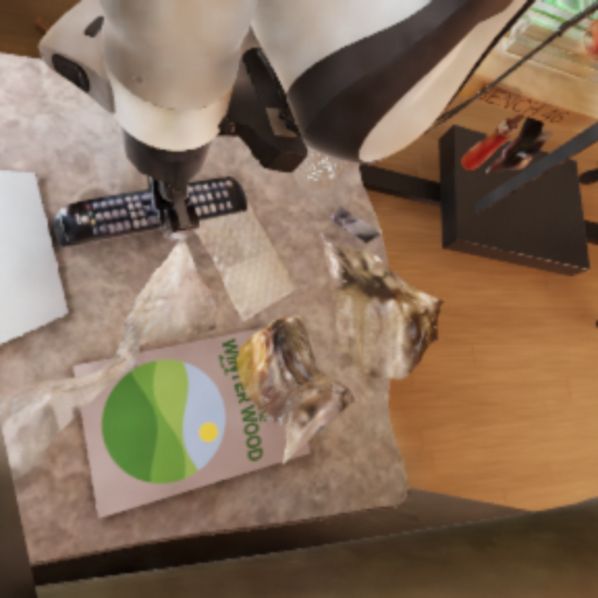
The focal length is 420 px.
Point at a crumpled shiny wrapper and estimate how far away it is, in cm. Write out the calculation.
Pixel: (293, 393)
Edge pixels: (255, 332), (320, 431)
Apparent size = sqrt((320 - 255)^2 + (431 - 332)^2) = 118 px
Actual size: about 12.3 cm
Distance from the camera = focal length * actual size / apparent size = 420 * 12.3 / 118 = 43.8 cm
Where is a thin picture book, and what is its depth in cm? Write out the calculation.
Pixel: (133, 457)
Edge pixels: (85, 443), (253, 402)
Apparent size = sqrt((253 - 85)^2 + (443 - 402)^2) = 173 px
Actual size: about 17.7 cm
Distance from the camera = focal length * actual size / apparent size = 420 * 17.7 / 173 = 43.0 cm
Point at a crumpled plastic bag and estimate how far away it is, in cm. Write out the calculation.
Pixel: (383, 302)
Edge pixels: (339, 344), (389, 270)
Apparent size = sqrt((389 - 339)^2 + (344 - 270)^2) = 89 px
Actual size: about 12.0 cm
Distance from the camera = focal length * actual size / apparent size = 420 * 12.0 / 89 = 56.6 cm
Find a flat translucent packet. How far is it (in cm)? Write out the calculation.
Pixel: (248, 283)
Edge pixels: (224, 216), (271, 305)
Apparent size = sqrt((271 - 224)^2 + (305 - 216)^2) = 101 px
Actual size: about 12.3 cm
Distance from the camera = focal length * actual size / apparent size = 420 * 12.3 / 101 = 51.1 cm
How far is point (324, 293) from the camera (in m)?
0.540
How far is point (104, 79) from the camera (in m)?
0.275
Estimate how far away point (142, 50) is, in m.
0.233
